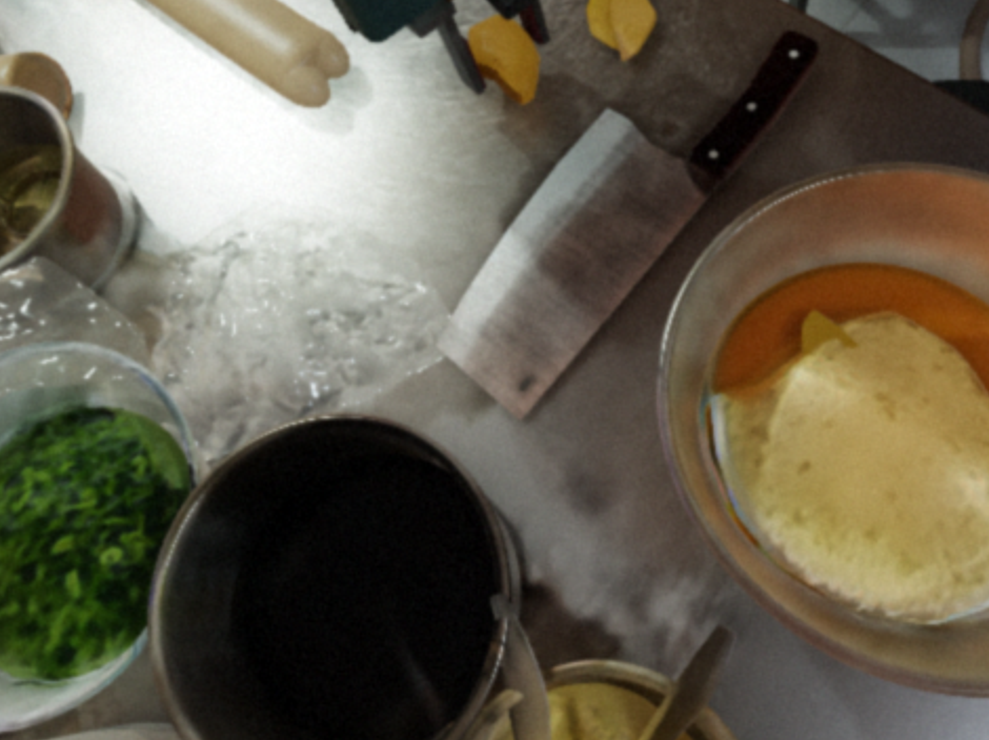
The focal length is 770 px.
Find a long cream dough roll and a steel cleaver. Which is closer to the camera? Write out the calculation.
Long cream dough roll: pixel (255, 13), depth: about 51.8 cm
Steel cleaver: pixel (590, 265), depth: about 46.1 cm
Depths: 46.1 < 51.8
Answer: steel cleaver
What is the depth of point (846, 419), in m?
0.36
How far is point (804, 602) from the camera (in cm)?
34.8
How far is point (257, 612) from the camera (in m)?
0.38
